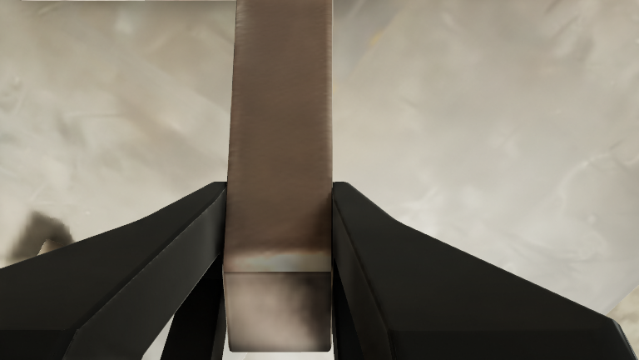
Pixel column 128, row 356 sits 7.2 cm from the camera.
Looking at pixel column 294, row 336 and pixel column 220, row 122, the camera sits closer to pixel column 294, row 336.
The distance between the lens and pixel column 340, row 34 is 30.3 cm.
